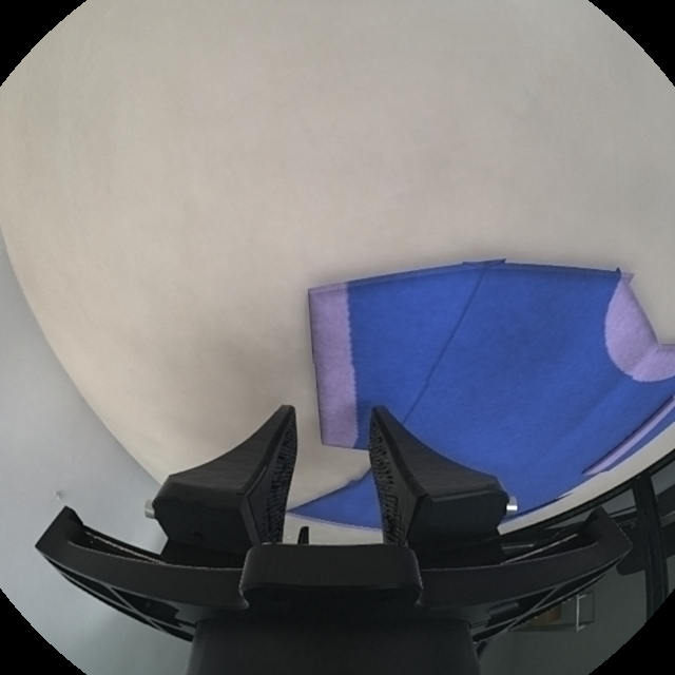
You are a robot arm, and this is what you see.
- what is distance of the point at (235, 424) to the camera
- 19.0 cm
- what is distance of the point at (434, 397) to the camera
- 12.6 cm
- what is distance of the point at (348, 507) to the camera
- 28.7 cm
